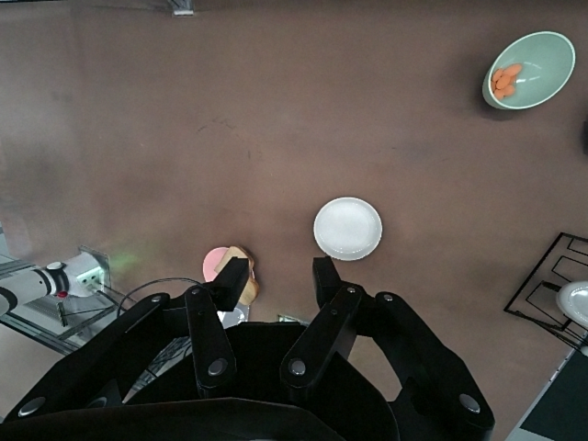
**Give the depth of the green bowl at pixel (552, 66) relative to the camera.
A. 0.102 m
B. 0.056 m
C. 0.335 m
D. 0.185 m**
C.

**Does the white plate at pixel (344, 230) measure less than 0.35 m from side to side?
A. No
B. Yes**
B.

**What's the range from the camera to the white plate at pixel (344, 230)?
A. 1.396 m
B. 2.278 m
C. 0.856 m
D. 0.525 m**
D.

